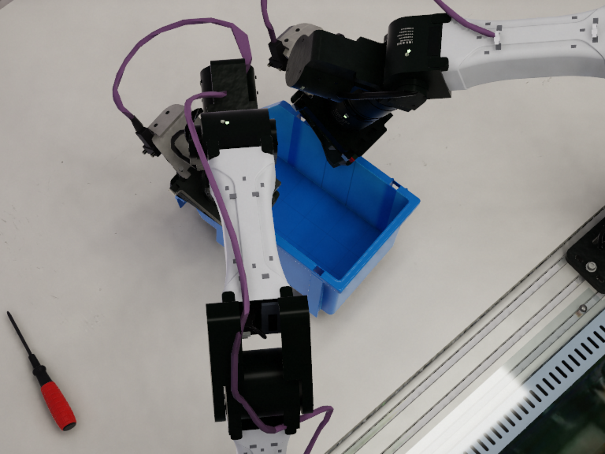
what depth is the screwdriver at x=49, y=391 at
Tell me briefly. 1.77 m or so.
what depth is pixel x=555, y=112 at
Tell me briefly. 1.97 m or so.
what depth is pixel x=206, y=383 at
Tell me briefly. 1.81 m or so.
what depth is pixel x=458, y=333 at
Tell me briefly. 1.84 m or so.
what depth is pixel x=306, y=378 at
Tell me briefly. 1.40 m or so.
